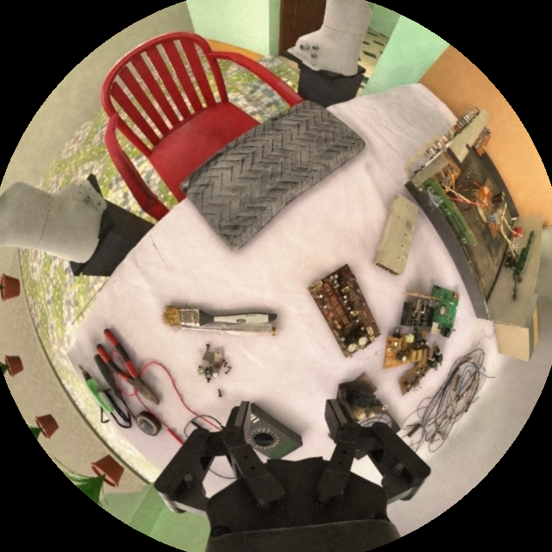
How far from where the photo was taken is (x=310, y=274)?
1.043 feet

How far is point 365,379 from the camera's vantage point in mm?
309

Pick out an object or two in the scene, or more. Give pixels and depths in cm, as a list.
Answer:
- heat sink (396, 262): 29.3 cm
- small board (354, 398): 28.6 cm
- brown circuit board (348, 317): 31.2 cm
- red handled pliers (146, 392): 29.4 cm
- red plastic chair (188, 155): 59.0 cm
- grey textured mat (246, 168): 30.2 cm

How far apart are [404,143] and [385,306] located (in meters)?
0.39

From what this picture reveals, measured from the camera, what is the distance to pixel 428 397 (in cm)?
31.2

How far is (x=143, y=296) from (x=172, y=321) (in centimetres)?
8.1

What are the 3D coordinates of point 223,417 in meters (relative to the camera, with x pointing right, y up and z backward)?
(-0.100, -0.269, -0.307)

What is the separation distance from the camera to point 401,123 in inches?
13.17

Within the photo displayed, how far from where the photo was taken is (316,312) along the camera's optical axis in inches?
12.44

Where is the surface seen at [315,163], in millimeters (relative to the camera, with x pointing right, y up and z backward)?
(68, 195, -305)

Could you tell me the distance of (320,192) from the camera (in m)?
0.32

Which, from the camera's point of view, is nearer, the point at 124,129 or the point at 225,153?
the point at 225,153

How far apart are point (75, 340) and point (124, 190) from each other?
1.14 metres

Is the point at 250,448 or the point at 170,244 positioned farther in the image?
the point at 170,244

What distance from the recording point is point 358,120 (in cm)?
33.2

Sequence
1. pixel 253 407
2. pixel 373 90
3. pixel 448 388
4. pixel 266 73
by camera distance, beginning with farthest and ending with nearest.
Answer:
pixel 373 90 > pixel 266 73 > pixel 448 388 > pixel 253 407

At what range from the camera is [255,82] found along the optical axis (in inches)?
38.31

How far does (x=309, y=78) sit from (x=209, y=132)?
1.361 feet
